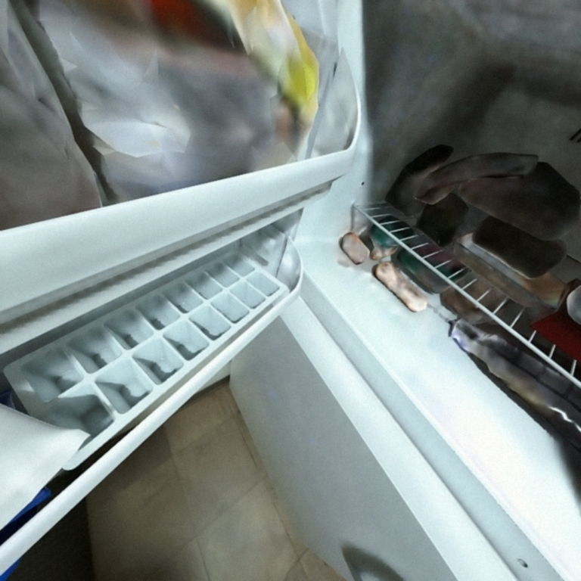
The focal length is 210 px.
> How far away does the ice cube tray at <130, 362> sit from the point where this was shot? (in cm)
21.4 cm.
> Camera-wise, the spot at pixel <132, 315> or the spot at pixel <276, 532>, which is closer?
The spot at pixel <132, 315>.
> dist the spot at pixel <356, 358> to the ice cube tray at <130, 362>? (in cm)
35.5 cm.
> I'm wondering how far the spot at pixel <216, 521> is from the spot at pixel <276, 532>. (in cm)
29.5 cm.
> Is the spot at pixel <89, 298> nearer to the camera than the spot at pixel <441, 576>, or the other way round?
The spot at pixel <89, 298>.
